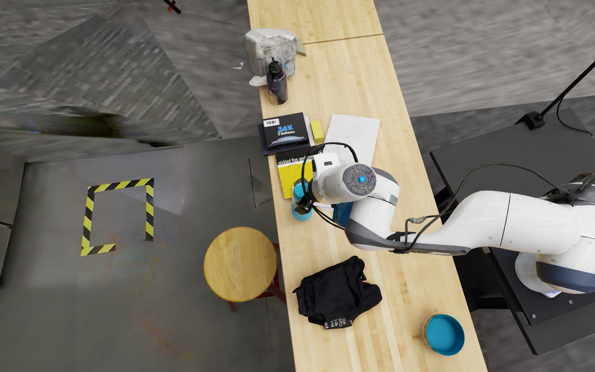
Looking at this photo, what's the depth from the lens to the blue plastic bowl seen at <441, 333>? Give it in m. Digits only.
1.06
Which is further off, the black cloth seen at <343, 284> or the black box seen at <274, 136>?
black box
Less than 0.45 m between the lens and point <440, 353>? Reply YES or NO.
NO.
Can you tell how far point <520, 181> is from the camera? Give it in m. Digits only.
1.31
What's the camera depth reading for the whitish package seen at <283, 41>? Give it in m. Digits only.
1.19
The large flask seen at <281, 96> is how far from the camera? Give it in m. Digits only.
1.32
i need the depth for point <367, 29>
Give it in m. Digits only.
1.52
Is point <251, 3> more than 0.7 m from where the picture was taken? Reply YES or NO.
YES.
